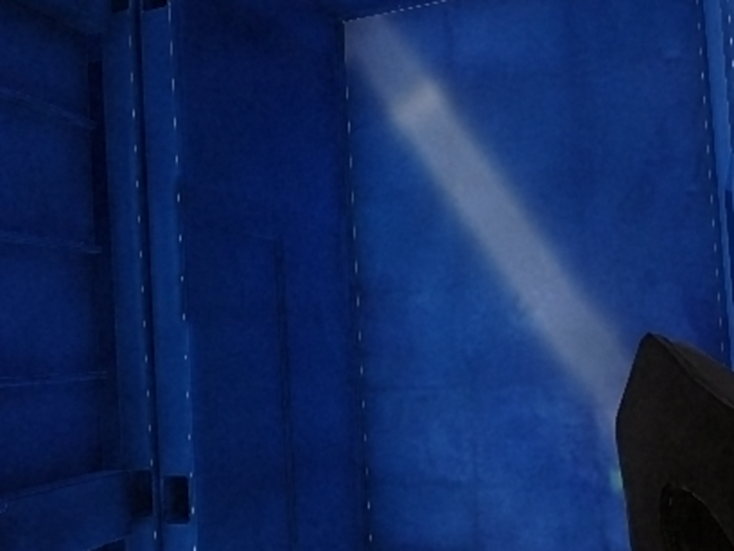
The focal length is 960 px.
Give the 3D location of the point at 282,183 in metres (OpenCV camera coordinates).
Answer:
(-0.027, -0.029, 0.302)

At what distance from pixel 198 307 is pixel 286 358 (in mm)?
52

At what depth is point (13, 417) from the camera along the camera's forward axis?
0.713 ft

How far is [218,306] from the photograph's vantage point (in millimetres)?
260

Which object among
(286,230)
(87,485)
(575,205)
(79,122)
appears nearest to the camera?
(87,485)

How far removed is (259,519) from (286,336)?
57 millimetres

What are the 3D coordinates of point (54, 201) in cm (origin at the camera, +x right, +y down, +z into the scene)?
(-7.9, -1.9, 23.9)

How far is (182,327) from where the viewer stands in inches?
9.62

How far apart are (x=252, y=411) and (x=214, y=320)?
3.3 centimetres

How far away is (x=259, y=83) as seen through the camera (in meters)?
0.29

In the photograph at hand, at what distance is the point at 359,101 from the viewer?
35.1cm

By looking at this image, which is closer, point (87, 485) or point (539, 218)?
point (87, 485)

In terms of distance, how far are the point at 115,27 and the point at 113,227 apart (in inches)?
2.12

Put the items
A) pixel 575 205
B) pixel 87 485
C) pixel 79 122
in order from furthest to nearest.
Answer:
pixel 575 205 → pixel 79 122 → pixel 87 485

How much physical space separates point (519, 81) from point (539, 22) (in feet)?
0.07

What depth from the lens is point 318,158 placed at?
1.082ft

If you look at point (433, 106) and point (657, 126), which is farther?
point (433, 106)

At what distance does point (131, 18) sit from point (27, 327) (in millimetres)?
88

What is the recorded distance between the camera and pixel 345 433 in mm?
332

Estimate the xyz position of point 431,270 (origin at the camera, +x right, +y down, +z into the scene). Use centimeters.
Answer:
(2.2, -0.2, 33.9)

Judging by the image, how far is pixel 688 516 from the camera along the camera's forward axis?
0.09 metres

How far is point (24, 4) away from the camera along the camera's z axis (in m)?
0.23
